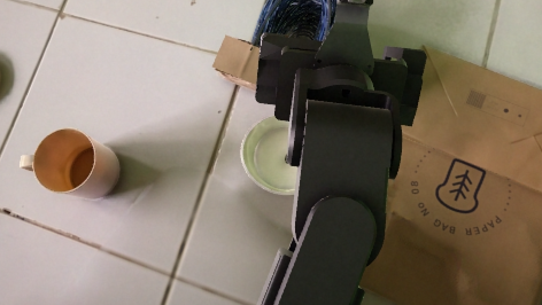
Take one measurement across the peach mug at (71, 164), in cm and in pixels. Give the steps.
Physical size ≈ 8.2 cm
Edges: (54, 192), (90, 136)
Size in the image = √((90 - 54)² + (192 - 136)²) = 67 px
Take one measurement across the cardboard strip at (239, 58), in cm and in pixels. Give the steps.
Physical size ≈ 4.5 cm
Edges: (233, 75), (246, 43)
Size in the image = √((246 - 233)² + (75 - 43)²) = 35 px
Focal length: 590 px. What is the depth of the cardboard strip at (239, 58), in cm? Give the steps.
Distance = focal length × physical size / size in the image = 590 × 4.5 / 35 = 75.9 cm
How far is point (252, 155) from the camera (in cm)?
78.4
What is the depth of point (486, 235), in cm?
71.4
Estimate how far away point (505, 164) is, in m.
0.732
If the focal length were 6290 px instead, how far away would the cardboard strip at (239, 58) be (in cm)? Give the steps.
Distance = focal length × physical size / size in the image = 6290 × 4.5 / 35 = 808.7 cm
